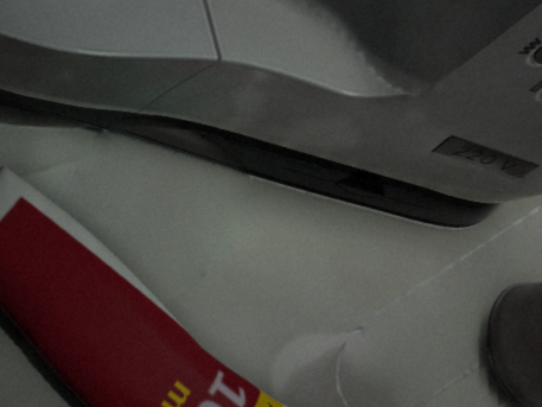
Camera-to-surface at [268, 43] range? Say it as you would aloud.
three hundred five millimetres

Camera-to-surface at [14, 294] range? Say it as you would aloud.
three hundred one millimetres

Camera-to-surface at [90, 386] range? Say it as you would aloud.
three hundred five millimetres

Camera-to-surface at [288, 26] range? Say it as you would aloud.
three hundred eleven millimetres

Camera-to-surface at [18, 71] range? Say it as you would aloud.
two hundred eighty-three millimetres

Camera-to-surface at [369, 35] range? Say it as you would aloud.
three hundred twenty-six millimetres

